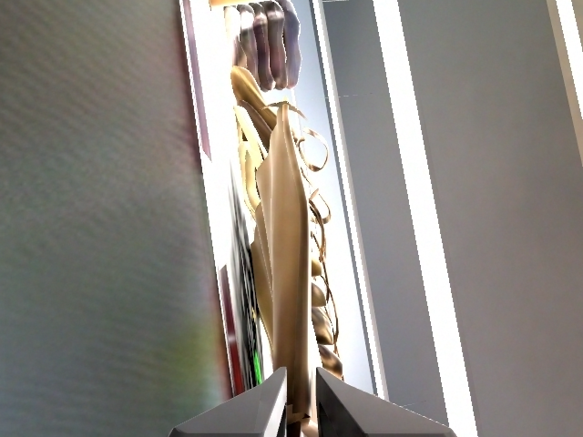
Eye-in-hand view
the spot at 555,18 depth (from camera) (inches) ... 31.9
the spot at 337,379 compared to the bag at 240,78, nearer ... spot at 337,379
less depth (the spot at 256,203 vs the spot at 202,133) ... spot at 202,133
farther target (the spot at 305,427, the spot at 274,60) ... spot at 274,60
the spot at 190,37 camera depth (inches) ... 6.0
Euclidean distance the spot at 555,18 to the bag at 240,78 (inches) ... 35.7
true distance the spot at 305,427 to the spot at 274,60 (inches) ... 39.1
